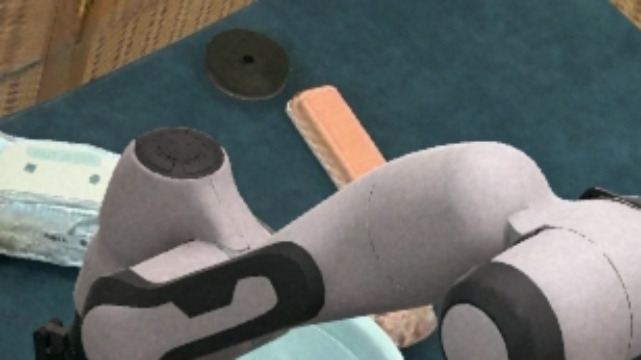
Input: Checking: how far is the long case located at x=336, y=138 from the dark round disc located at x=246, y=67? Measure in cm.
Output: Looks like 12 cm.
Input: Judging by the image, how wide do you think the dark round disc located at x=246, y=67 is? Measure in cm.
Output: Looks like 8 cm.
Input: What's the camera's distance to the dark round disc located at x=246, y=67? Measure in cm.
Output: Maybe 470 cm.
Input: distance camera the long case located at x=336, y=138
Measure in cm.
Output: Its depth is about 466 cm.
